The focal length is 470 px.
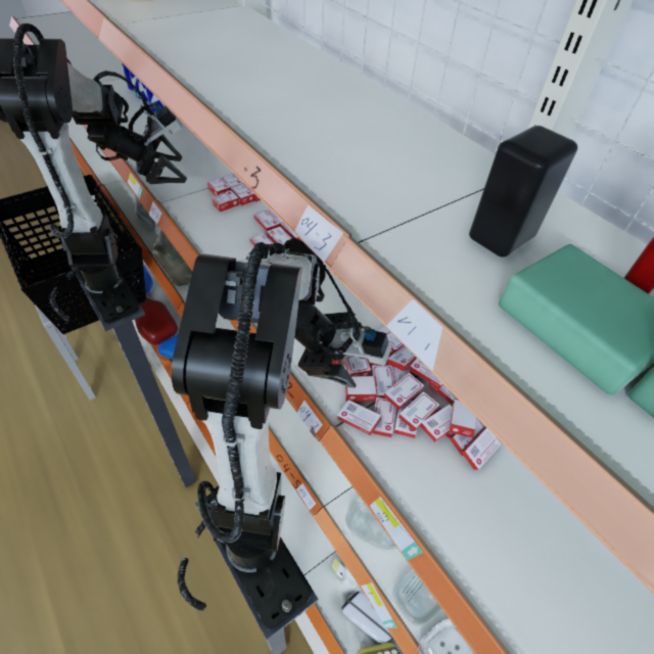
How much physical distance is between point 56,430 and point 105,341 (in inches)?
17.73

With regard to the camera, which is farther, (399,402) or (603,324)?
(399,402)

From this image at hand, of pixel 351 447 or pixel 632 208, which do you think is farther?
pixel 351 447

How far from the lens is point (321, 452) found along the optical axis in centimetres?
116.5

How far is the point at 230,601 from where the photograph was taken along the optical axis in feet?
4.903

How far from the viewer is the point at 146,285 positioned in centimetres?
210.8

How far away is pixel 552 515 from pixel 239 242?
0.829 meters

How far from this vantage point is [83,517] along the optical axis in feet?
5.372

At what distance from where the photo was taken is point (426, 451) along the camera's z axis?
786 millimetres

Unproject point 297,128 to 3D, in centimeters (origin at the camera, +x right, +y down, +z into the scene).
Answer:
(-4.1, -27.8, 66.2)

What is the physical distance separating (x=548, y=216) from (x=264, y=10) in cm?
82.6

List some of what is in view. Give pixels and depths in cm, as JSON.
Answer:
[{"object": "black rounded block", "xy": [506, 222], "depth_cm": 46.7}, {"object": "green rounded block", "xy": [604, 330], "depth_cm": 38.3}]

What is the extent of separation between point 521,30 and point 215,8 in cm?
66.1

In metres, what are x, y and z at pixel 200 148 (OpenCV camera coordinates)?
(-0.367, -0.518, 1.374)

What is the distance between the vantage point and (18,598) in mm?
1472

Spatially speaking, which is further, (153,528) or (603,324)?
(153,528)

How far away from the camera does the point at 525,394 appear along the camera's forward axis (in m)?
0.371

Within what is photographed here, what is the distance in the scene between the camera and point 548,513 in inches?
28.66
